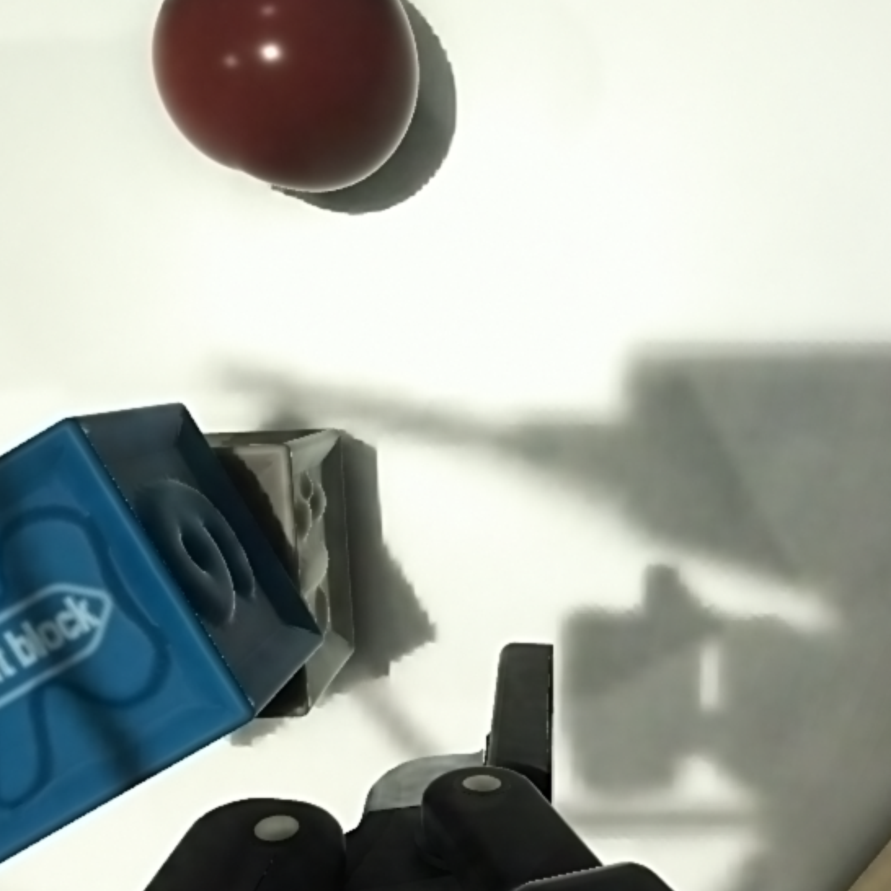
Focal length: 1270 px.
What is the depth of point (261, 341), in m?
0.294
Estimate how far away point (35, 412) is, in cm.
29.8
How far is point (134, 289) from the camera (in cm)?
29.3
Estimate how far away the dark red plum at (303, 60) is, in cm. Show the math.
Actual span ≈ 5.1 cm
Endpoints: (161, 5), (416, 104)
Span in pixels = sqrt((416 - 161)^2 + (104 - 5)^2) = 274 px
Distance from the camera = focal length * actual span / span in pixels = 1270 * 5.1 / 274 = 23.6 cm
